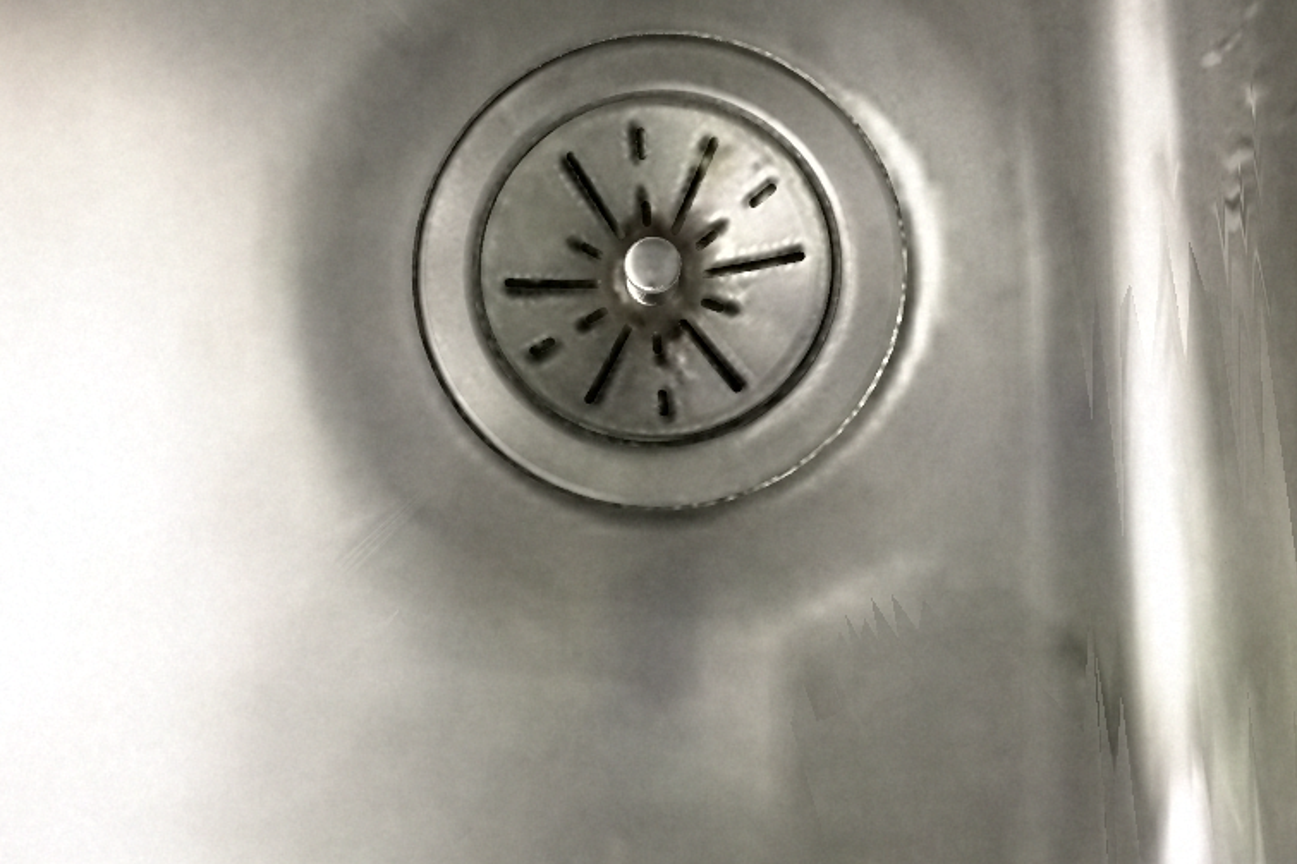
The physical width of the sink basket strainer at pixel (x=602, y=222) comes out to 3.3 in.
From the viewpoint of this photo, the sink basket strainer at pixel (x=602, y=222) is 10.1 in away.
